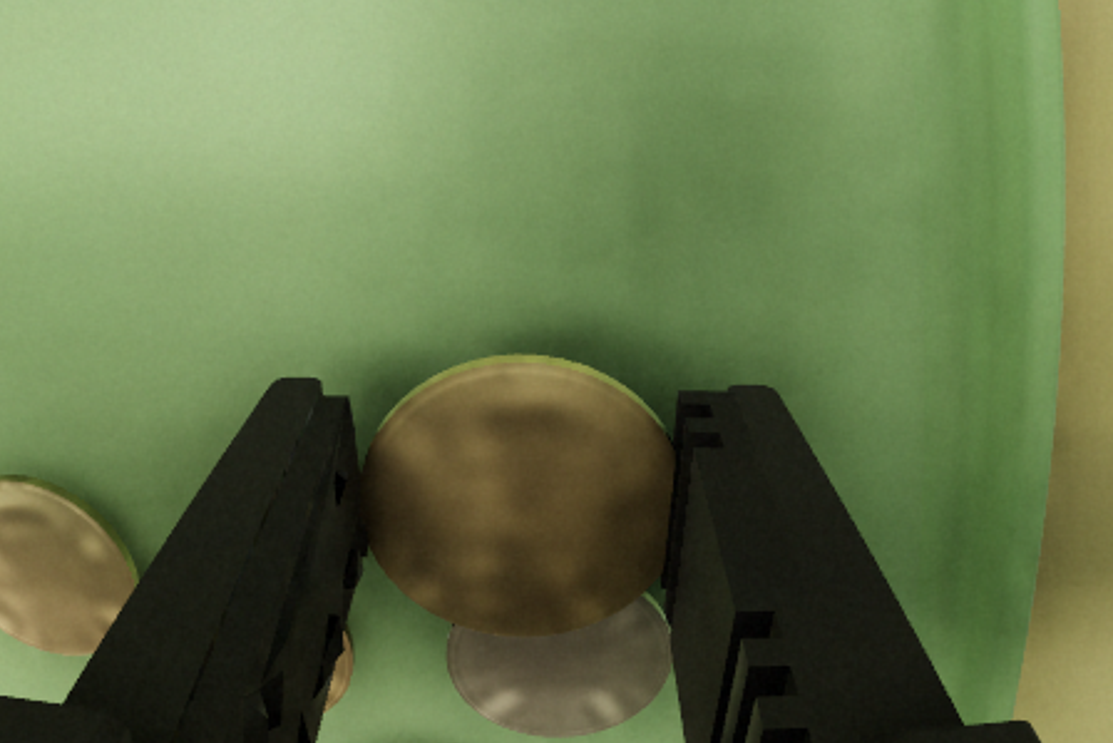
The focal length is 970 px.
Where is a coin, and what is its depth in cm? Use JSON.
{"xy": [580, 475], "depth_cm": 6.9}
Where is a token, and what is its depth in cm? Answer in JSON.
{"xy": [73, 585], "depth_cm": 9.8}
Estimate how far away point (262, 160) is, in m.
0.08
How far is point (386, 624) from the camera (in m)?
0.10
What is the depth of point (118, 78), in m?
0.08
